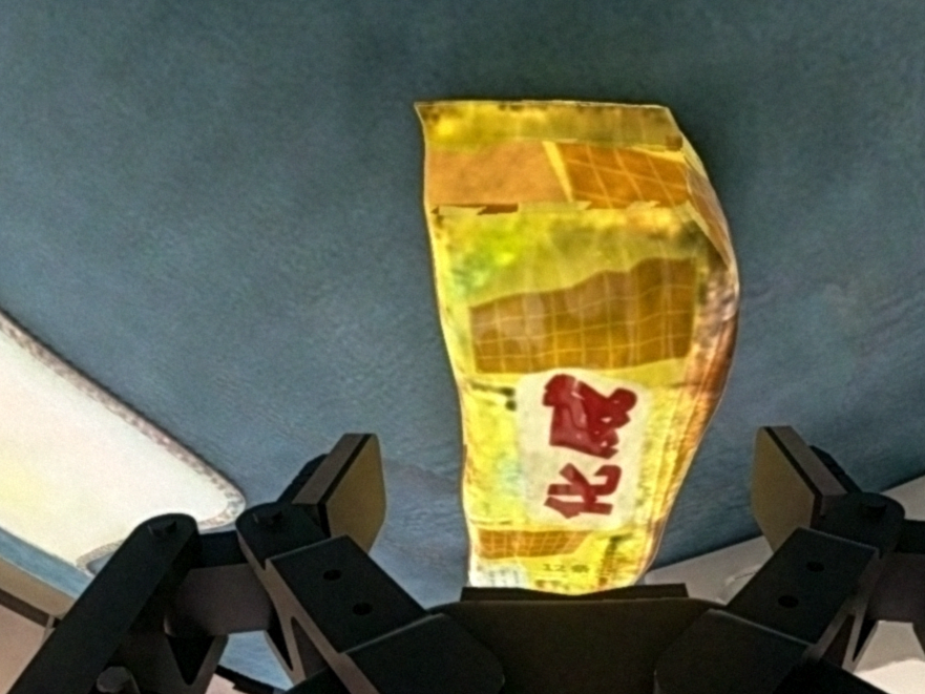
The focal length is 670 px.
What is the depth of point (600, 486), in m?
0.17
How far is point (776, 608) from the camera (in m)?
0.07
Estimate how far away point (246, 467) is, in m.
0.25
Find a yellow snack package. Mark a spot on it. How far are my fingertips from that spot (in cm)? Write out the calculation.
Where the fingertips would meet: at (568, 460), depth ≈ 15.4 cm
Yellow snack package: at (567, 271), depth ≈ 11.8 cm
Ahead = object depth - fingertip depth = 11.8 - 15.4 = -3.6 cm
Right of the fingertips ≈ -0.2 cm
Down from the fingertips ≈ -3.9 cm
Distance = √(ahead² + right² + down²) = √((-3.6)² + (-0.2)² + (-3.9)²) = 5.3 cm
